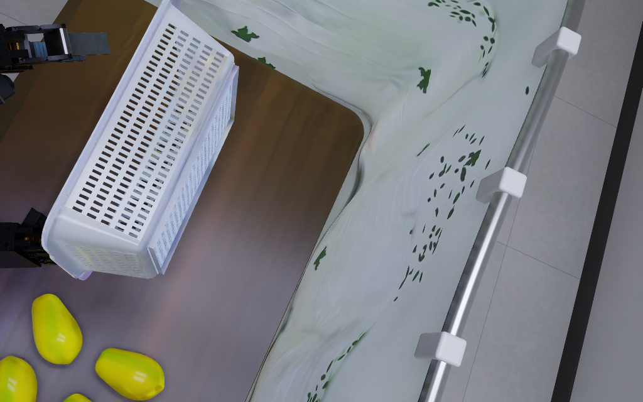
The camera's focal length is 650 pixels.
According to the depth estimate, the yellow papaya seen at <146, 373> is 1.012 metres from the camera.
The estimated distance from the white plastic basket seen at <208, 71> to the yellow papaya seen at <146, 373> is 0.505 metres.
